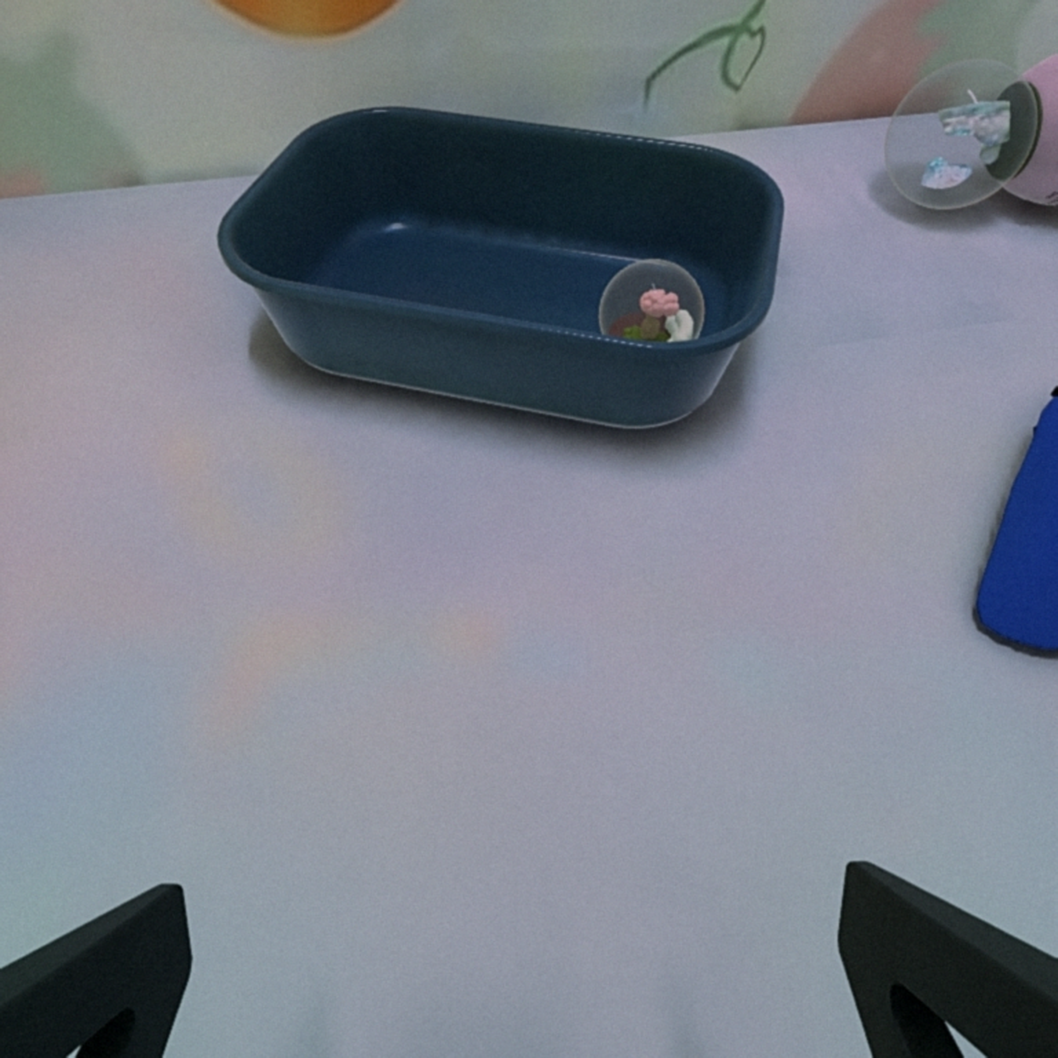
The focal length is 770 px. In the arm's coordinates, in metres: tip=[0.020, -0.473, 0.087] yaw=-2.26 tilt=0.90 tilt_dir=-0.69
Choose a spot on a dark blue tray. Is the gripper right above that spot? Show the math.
Dark blue tray: pixel (401, 263)
Going straight down, the gripper lands at: (520, 1013)
Error right in the image ≈ -0.069 m
Error up in the image ≈ 0.355 m
Image right, in the arm's axes = (cos(yaw), sin(yaw)) = (cos(-2.26), sin(-2.26)) = (-0.636, -0.772)
Image up, in the arm's axes = (-sin(yaw), cos(yaw)) = (0.772, -0.636)
Move = error right × image right + error up × image up = -0.069 × (-0.636, -0.772) + 0.355 × (0.772, -0.636) = (0.318, -0.173) m
New position = tip + move = (0.020, -0.473) + (0.318, -0.173) = (0.338, -0.646) m
Distance to move = √(0.318² + (-0.173)²) = 0.362 m
Lined up (within 0.02 m)? 0.362 ≥ 0.02, so no
